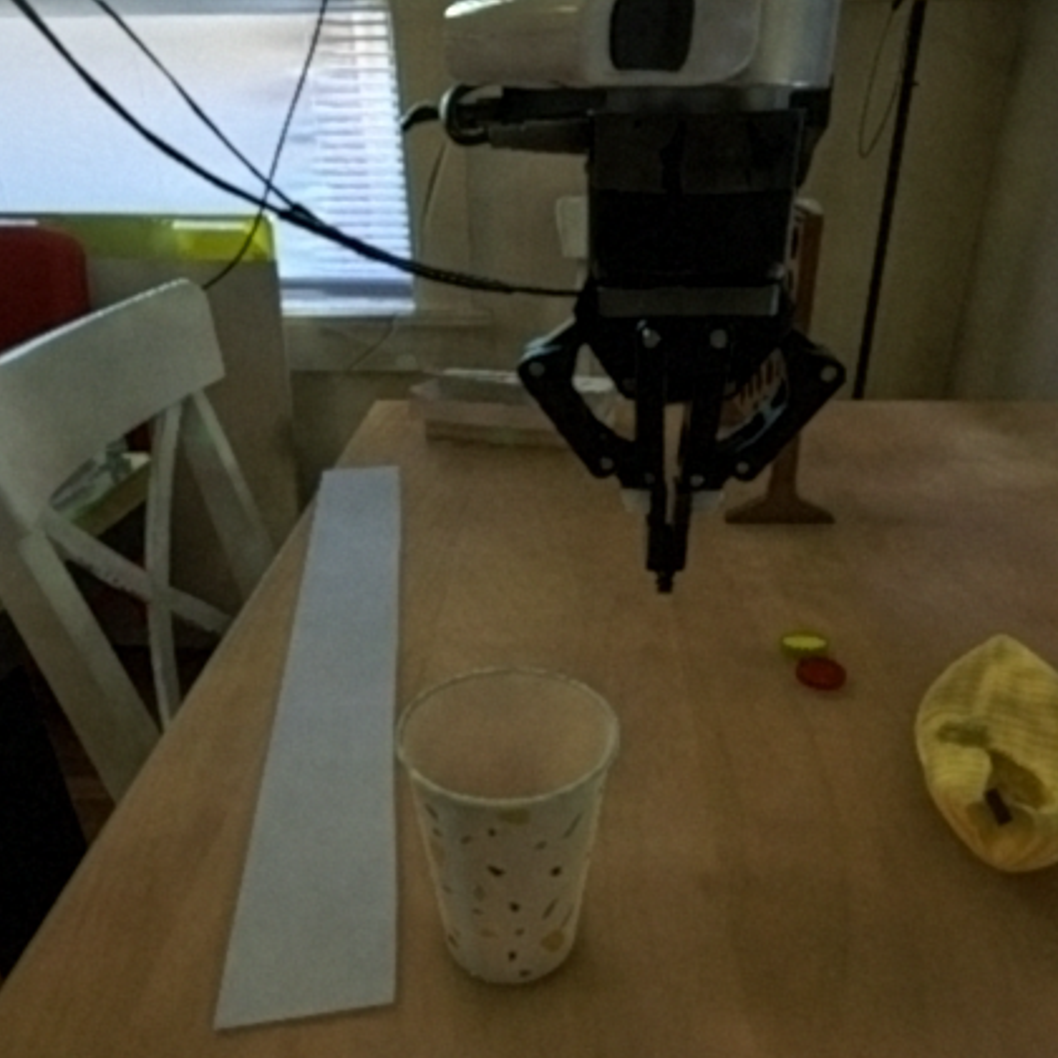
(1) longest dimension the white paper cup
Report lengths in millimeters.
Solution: 127 mm
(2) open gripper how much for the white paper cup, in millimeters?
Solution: 71 mm
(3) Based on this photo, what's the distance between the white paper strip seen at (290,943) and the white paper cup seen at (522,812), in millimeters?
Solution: 151 mm
